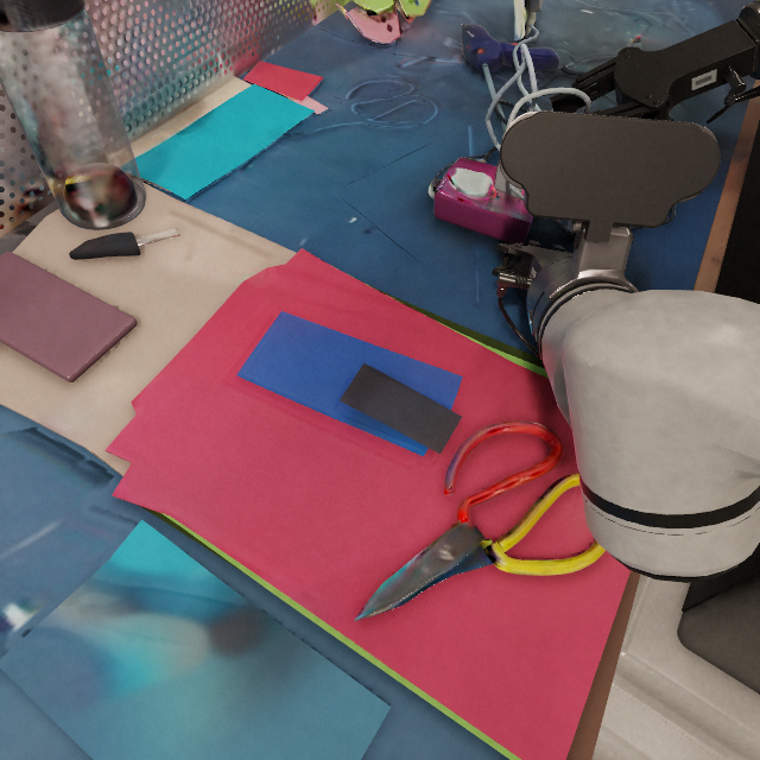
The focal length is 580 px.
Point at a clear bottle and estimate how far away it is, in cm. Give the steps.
Location: (89, 144)
Opposite edges: (39, 31), (102, 230)
Apparent size = sqrt((102 - 39)^2 + (230 - 31)^2) = 209 px
True size: about 16.3 cm
Distance from the camera = focal length * true size / apparent size = 580 * 16.3 / 209 = 45.2 cm
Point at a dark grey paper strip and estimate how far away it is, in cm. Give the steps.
Location: (378, 387)
Opposite edges: (351, 381), (451, 436)
Apparent size = sqrt((451 - 351)^2 + (436 - 381)^2) = 114 px
True size: about 8.7 cm
Distance from the camera = focal length * true size / apparent size = 580 * 8.7 / 114 = 44.3 cm
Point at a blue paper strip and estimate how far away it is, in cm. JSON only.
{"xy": [298, 362], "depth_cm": 45.4}
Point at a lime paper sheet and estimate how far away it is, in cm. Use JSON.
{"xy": [203, 540], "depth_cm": 37.0}
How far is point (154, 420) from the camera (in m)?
0.417
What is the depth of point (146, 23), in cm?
56.4
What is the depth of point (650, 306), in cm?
17.1
